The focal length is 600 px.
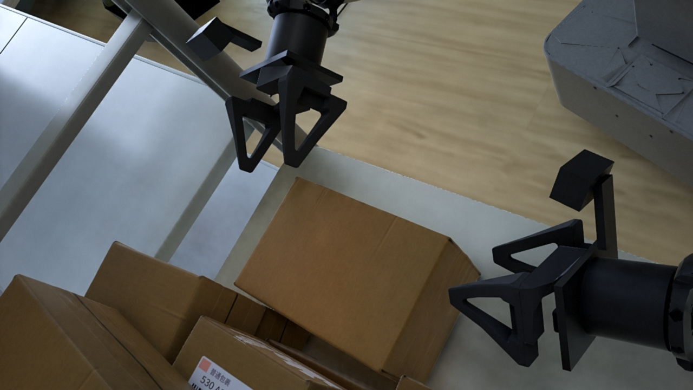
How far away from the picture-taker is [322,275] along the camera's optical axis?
1.855 feet

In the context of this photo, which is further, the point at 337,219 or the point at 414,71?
the point at 414,71

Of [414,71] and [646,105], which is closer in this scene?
[646,105]

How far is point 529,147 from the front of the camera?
146.3cm

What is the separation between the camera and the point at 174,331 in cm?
49.2

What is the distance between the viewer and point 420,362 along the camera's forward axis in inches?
21.89

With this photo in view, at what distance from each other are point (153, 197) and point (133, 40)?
26.1 cm

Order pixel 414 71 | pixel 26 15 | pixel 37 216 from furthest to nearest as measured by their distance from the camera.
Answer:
pixel 414 71
pixel 26 15
pixel 37 216

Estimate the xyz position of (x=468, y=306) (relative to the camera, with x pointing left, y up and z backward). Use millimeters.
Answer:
(-94, -87, -467)

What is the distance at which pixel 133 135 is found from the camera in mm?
866

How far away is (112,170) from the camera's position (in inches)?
33.59

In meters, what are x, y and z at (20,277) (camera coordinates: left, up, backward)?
(0.243, -0.062, -0.448)

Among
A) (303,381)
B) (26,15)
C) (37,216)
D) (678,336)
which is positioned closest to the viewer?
(678,336)

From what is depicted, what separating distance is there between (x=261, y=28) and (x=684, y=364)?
194.8 cm

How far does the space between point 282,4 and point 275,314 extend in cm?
31.0

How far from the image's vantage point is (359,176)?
2.380ft

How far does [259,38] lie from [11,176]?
64.56 inches

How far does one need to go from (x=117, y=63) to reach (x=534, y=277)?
42.8cm

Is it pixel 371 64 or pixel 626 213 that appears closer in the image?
pixel 626 213

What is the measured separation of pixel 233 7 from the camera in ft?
7.438

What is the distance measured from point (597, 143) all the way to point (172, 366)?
3.903 feet

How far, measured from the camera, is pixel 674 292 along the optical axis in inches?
14.84

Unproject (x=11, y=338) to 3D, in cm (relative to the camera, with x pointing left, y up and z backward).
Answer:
(23.4, -10.1, -42.0)
